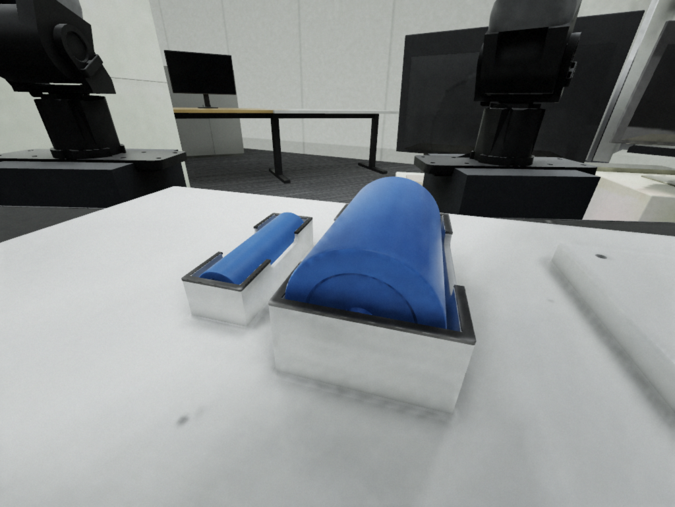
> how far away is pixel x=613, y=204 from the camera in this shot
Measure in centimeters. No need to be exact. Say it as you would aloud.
one hundred nine centimetres
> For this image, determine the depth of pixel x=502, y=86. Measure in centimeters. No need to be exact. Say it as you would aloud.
thirty centimetres
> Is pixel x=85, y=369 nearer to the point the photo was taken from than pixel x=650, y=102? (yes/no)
yes
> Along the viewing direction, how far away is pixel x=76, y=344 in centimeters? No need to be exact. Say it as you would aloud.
seven centimetres
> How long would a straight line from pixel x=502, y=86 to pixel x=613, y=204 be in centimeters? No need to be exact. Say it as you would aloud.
one hundred eighteen centimetres
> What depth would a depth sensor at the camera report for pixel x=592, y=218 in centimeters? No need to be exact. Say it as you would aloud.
one hundred twenty centimetres
